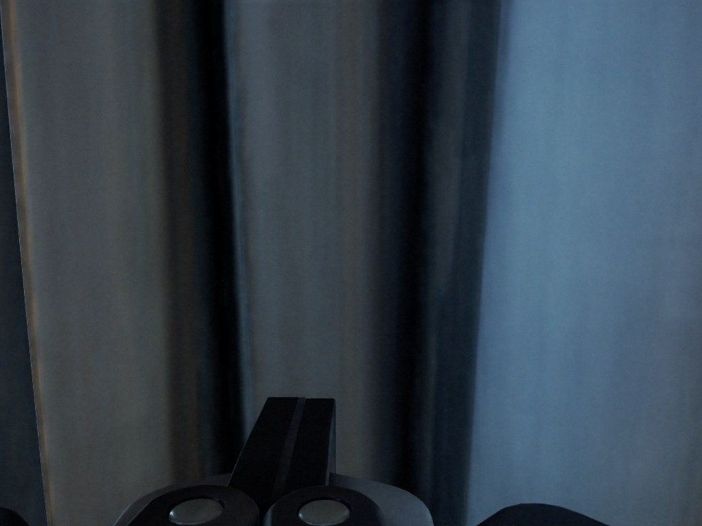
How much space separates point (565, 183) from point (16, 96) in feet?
0.51

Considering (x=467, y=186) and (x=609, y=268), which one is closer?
(x=609, y=268)

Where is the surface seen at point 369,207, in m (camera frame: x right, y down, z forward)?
(0.007, -0.022, 0.220)

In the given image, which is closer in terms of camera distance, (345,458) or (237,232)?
(237,232)

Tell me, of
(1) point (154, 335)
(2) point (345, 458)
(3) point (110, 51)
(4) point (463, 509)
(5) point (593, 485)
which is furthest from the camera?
(4) point (463, 509)

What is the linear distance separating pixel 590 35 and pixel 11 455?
0.763 feet

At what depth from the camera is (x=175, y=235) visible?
6.84 inches

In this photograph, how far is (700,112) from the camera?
166 mm

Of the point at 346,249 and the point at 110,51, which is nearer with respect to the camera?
the point at 110,51

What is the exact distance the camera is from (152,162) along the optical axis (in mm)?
161

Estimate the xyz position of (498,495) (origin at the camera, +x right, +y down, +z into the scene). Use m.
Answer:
(0.055, 0.086, 0.206)

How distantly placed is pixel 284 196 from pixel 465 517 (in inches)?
6.05

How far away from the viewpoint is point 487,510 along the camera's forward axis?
0.688ft

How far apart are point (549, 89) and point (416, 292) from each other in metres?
0.14

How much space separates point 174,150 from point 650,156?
0.15 m

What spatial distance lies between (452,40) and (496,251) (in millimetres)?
116

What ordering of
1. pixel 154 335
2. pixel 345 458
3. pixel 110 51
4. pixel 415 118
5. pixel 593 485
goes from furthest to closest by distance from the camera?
pixel 415 118 > pixel 345 458 > pixel 593 485 > pixel 154 335 > pixel 110 51

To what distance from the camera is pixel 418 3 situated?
0.27 metres

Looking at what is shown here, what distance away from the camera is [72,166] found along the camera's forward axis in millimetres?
142

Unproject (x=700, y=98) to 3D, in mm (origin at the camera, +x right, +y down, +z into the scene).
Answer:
(104, -49, 165)

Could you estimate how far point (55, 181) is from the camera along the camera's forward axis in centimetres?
13.9

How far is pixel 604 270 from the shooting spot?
0.588 feet

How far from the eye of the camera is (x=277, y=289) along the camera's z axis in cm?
18.9
